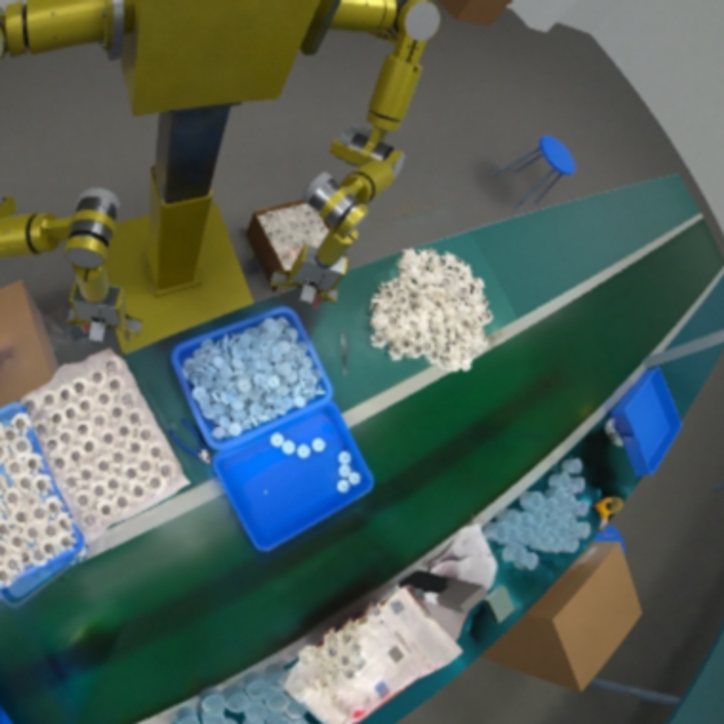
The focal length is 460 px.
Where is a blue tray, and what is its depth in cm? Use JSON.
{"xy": [290, 496], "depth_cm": 105.0}
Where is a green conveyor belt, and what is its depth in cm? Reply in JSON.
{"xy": [244, 606], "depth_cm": 94.4}
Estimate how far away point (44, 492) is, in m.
0.792
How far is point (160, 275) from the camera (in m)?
1.410
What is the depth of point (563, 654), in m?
1.116
